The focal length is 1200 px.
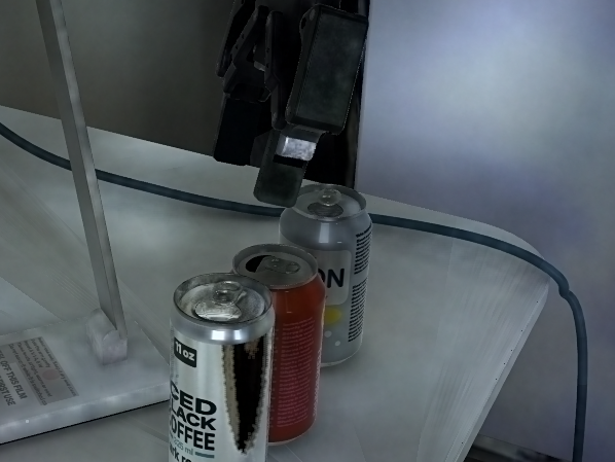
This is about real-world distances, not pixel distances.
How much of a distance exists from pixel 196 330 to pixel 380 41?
1.104 m

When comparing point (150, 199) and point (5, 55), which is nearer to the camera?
point (150, 199)

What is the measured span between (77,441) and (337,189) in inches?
9.92

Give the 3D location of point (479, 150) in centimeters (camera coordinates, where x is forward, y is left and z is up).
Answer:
(168.3, -24.2, 11.3)

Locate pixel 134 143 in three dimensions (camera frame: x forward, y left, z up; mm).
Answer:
(1201, 174, 88)

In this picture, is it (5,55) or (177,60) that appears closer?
(5,55)

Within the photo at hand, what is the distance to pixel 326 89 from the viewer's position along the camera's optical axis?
0.575m

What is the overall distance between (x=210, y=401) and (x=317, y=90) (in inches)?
7.26

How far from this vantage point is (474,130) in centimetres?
167.3

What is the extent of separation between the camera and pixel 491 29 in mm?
1602

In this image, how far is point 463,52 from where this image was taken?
1632 mm

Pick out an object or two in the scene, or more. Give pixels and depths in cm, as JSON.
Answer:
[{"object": "silver can", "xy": [242, 322], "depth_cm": 62.7}, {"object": "white desk lamp", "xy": [56, 377], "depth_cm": 81.2}]

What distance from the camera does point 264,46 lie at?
2.096ft

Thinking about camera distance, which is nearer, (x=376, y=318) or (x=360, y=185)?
(x=376, y=318)

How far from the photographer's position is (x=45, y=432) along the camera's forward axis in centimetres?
78.3

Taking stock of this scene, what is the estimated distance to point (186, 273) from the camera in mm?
978

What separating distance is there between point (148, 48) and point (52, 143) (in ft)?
2.943

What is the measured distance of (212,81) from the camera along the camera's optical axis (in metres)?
2.342
